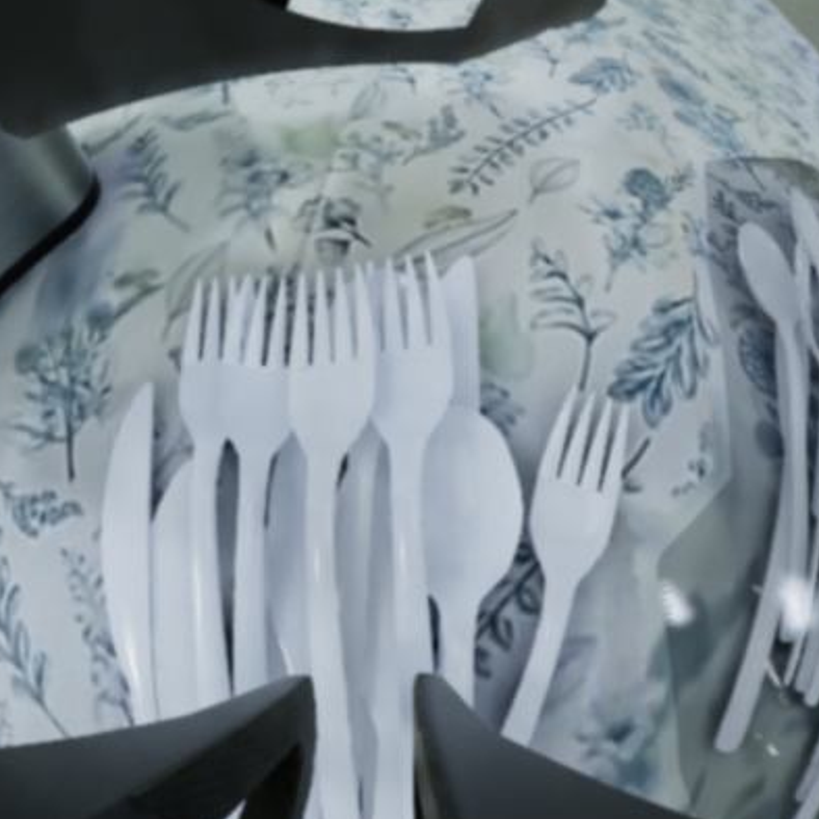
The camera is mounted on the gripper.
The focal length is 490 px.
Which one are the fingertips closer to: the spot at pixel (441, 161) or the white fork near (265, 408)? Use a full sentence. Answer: Between the spot at pixel (441, 161) and the white fork near (265, 408), the closer to the fingers is the white fork near (265, 408).
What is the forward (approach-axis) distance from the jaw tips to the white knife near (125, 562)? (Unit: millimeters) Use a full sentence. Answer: Depth-wise, along the approach, the white knife near (125, 562) lies in front of the fingers by 31 millimeters.
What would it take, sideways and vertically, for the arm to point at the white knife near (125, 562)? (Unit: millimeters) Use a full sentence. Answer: The in-plane displacement between the gripper axis and the white knife near (125, 562) amounts to 68 millimeters to the left and 14 millimeters up.
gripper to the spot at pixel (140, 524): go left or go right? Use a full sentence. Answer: To bring the tool in line with the spot at pixel (140, 524), nudge it left.
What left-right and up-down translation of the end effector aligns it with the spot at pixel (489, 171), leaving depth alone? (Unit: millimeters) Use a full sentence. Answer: Lining up the fingers on the spot at pixel (489, 171) means moving them 37 millimeters to the right and 140 millimeters up.
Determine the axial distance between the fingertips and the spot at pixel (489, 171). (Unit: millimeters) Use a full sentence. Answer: The remaining forward travel before the fingers are even with the spot at pixel (489, 171) is 94 millimeters.
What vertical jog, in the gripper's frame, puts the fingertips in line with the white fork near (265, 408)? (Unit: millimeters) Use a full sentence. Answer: For the arm to point straight at the white fork near (265, 408), its up/down shift in the gripper's own frame is 53 millimeters up.
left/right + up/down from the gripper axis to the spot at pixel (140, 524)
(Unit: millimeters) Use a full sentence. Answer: In the gripper frame, pointing the fingers straight at the spot at pixel (140, 524) calls for a shift of 64 millimeters to the left and 23 millimeters up.
